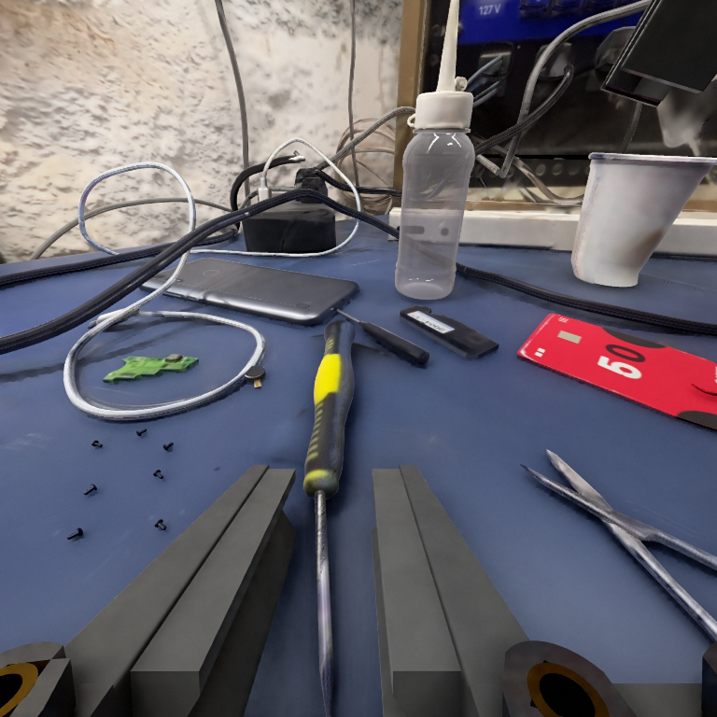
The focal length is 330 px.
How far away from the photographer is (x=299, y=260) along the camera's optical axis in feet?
1.031

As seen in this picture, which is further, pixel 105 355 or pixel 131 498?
pixel 105 355

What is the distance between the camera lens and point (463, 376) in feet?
0.528

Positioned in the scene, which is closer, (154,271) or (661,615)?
(661,615)

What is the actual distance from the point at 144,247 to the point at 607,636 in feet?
1.419

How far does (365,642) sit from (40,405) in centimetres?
15.9

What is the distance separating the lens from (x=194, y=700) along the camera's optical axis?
0.119 feet

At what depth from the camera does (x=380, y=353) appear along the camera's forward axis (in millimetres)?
178

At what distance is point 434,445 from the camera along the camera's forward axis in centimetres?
12.4

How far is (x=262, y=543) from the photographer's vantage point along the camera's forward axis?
60mm

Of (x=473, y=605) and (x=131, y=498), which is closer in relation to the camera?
(x=473, y=605)

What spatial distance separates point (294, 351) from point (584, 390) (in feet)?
0.471

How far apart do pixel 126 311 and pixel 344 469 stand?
6.32 inches

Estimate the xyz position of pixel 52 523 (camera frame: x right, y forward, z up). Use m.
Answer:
(-0.091, 0.098, -0.049)

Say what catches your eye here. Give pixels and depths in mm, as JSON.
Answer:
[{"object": "metal scissors", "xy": [622, 523], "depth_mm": 94}, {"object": "red card", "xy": [617, 359], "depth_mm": 166}, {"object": "yellow black screwdriver", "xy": [329, 418], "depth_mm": 116}, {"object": "black cable", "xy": [200, 235], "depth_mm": 195}, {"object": "clear squeeze bottle", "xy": [440, 203], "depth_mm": 199}, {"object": "white disposable cup", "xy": [610, 252], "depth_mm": 251}]

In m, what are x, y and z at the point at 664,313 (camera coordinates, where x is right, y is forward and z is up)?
(0.208, 0.224, 0.031)

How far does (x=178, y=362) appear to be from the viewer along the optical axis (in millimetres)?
165

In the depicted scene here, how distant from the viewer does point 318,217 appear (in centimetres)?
32.0
